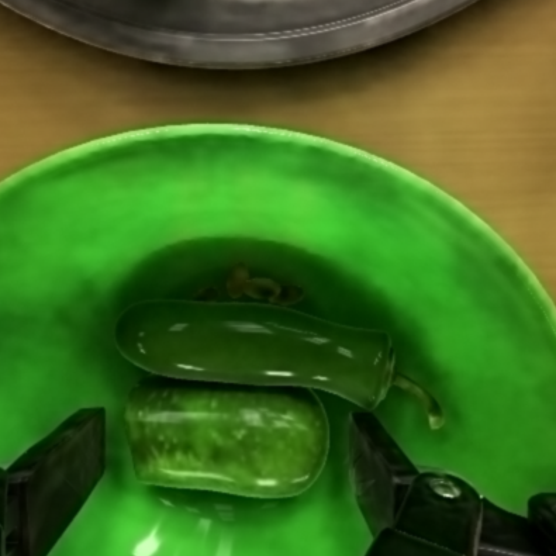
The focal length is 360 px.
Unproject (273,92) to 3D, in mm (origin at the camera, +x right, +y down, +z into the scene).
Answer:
(-2, -67, 124)

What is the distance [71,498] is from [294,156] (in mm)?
98

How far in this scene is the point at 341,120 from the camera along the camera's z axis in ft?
0.42

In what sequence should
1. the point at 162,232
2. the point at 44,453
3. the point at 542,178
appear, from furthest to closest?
the point at 542,178, the point at 162,232, the point at 44,453

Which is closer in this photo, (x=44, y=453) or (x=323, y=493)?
(x=44, y=453)

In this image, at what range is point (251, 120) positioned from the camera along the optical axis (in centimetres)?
12.6

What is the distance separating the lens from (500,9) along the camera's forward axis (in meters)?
0.12

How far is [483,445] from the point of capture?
103 mm

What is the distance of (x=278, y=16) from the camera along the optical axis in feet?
0.36

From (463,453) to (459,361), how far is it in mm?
28

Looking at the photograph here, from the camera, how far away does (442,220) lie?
0.07 metres

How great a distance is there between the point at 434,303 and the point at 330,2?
9.9 cm

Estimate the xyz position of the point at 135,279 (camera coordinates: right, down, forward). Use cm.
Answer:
(-5.0, -0.1, 12.2)

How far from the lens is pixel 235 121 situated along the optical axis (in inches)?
4.96

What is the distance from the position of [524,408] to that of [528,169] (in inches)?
3.58

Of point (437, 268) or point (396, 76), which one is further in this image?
point (396, 76)

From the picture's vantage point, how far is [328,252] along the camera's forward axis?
0.11m
